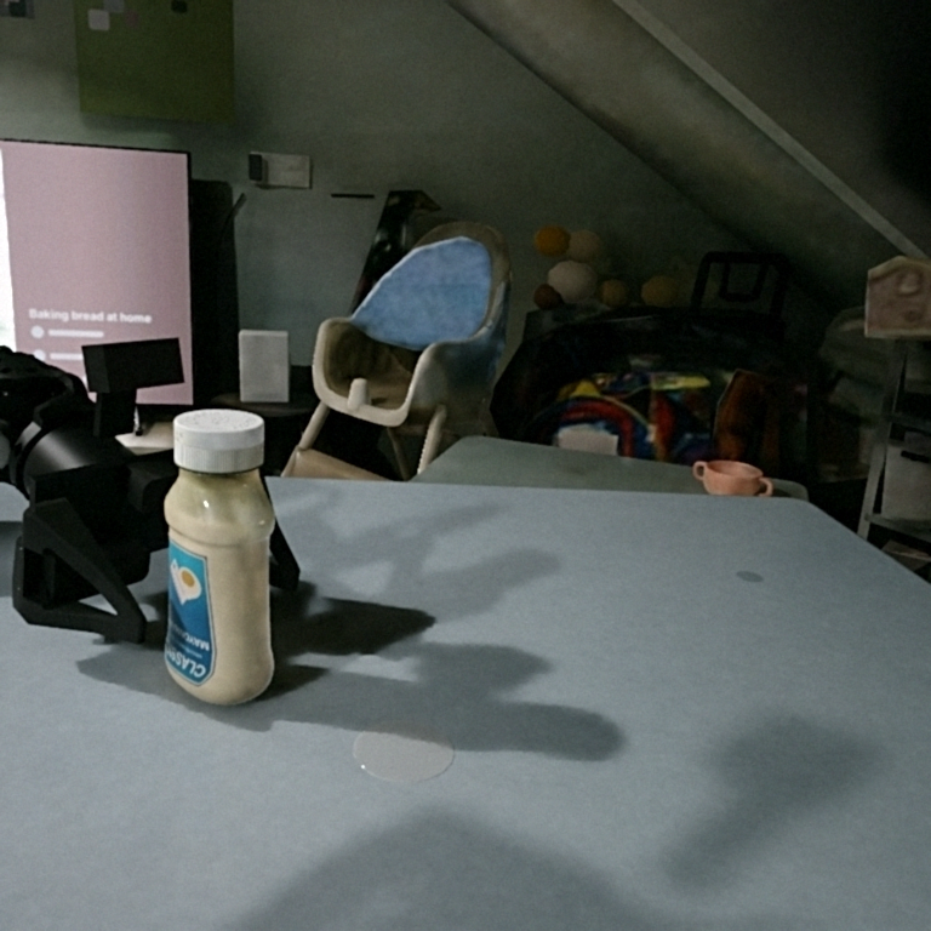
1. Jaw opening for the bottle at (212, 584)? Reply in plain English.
Edge to edge, the bottle at (212, 584) spans 0.05 meters.
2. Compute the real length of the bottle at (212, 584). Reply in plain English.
Based on the photo, the length of the bottle at (212, 584) is estimated at 0.11 meters.
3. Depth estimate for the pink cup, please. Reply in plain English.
Along the camera's viewing axis, the pink cup is 1.61 meters out.
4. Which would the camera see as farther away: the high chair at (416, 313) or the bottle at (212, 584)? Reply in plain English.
From the camera's viewpoint, the farther of the high chair at (416, 313) and the bottle at (212, 584) is the high chair.
